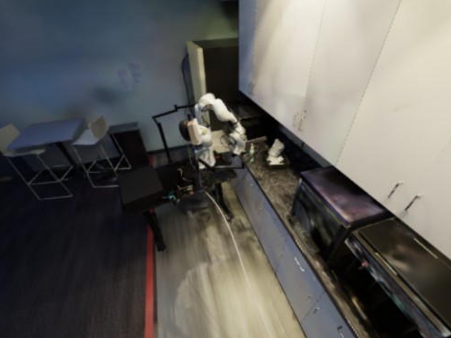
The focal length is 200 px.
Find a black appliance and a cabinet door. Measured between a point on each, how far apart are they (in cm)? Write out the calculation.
Black appliance: pixel (404, 296), depth ~ 74.5 cm
Cabinet door: pixel (295, 87), depth ~ 148.8 cm
Gap in the image plane ~ 117.4 cm
Depth gap = 148.8 - 74.5 = 74.3 cm
Straight-line distance = sqrt(gap in the image plane**2 + depth gap**2) = sqrt(117.4**2 + 74.3**2) = 138.9 cm
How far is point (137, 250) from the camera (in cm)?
231.9
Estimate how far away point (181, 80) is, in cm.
319.5
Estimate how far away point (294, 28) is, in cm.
135.5
